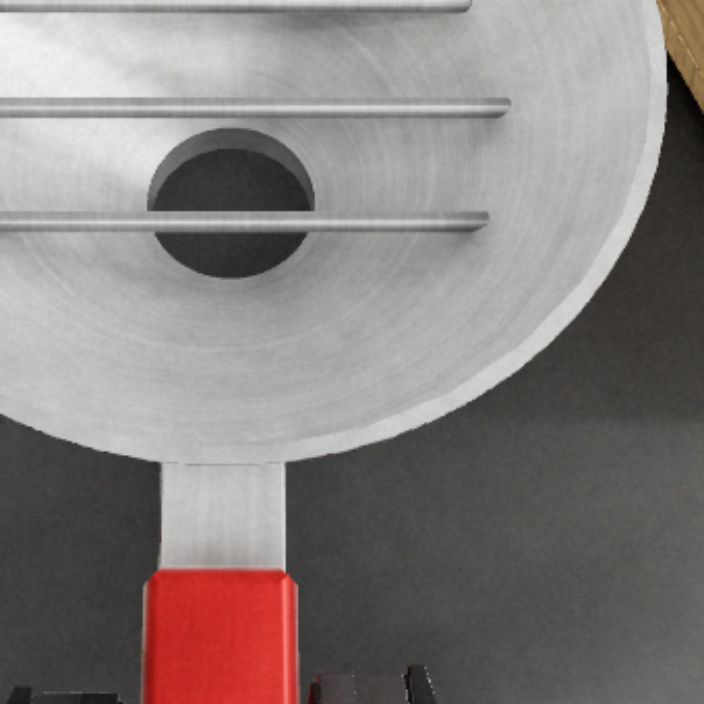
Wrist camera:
Q: the depth at pixel (526, 172)? Answer in m. A rough figure will do. Answer in JSON.
A: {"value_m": 0.12}
Q: Q: distance between pixel (290, 537) and pixel (106, 578)? Answer in m. A rough figure will do. Answer in JSON.
A: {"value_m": 0.04}
Q: What depth would a depth sensor at the camera report for pixel (545, 698)? Answer in m. A rough figure will do. Answer in JSON.
A: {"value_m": 0.18}
Q: What's the front-to-back distance from pixel (7, 36) to pixel (618, 390), relative to the camera? Answer in m. A rough figure will do. Answer in JSON.
A: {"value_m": 0.07}
Q: the depth at pixel (232, 558)? Answer in m. A rough figure will do. Answer in JSON.
A: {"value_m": 0.09}
Q: How far away from the viewer does pixel (290, 537) sit? Answer in m. A rough figure will do. Answer in JSON.
A: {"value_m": 0.18}
